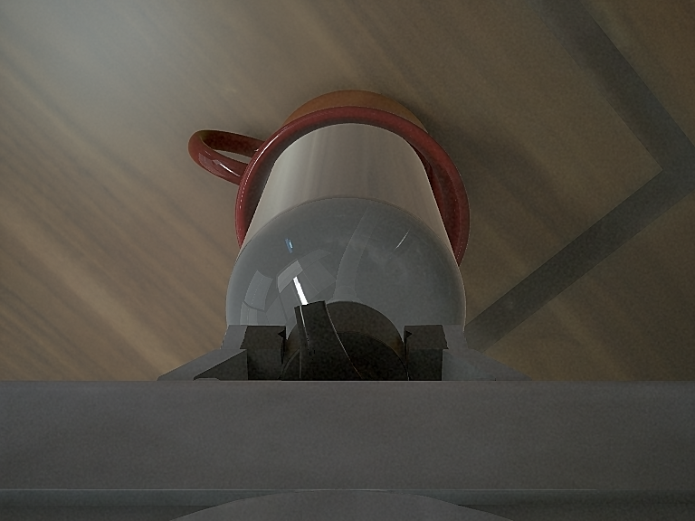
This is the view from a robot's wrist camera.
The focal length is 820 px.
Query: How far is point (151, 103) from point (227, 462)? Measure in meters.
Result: 0.279m.
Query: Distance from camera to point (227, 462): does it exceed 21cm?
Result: No.
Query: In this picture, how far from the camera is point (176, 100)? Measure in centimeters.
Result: 38.2cm.
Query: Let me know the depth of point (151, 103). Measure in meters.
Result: 0.383m.
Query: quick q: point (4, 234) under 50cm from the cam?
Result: Yes.
